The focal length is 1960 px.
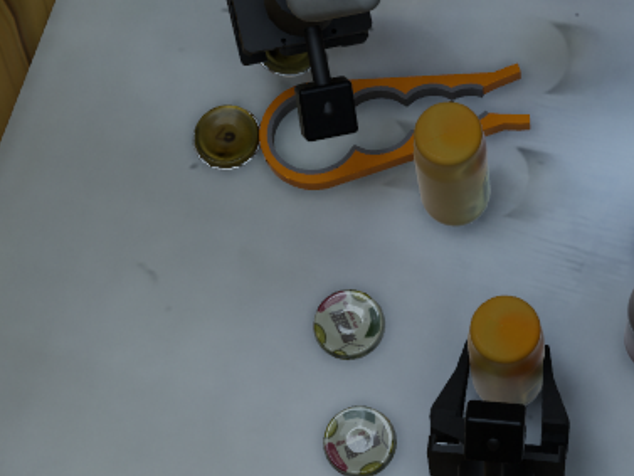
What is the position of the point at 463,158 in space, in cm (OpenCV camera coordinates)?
(11.0, -5.9, 147.4)

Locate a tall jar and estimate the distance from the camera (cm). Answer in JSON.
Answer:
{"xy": [439, 162], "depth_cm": 147.5}

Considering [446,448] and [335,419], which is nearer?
[446,448]

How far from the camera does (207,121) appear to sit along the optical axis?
5.410ft

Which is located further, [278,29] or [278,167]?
[278,167]

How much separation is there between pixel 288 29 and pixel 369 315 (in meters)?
0.243

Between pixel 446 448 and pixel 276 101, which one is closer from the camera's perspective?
pixel 446 448

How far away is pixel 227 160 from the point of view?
1634mm

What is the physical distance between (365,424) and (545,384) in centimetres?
16.4

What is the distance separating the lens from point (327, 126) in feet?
4.900

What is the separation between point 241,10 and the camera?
1.507 meters

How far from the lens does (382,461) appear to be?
153.4 cm

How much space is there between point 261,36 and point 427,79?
185 millimetres

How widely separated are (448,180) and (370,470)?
0.236m

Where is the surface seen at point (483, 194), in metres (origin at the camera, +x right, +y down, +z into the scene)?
(0.133, -0.035, 1.560)

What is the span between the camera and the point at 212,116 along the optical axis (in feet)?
5.413

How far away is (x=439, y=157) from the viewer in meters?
1.475

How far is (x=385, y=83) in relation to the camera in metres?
1.634
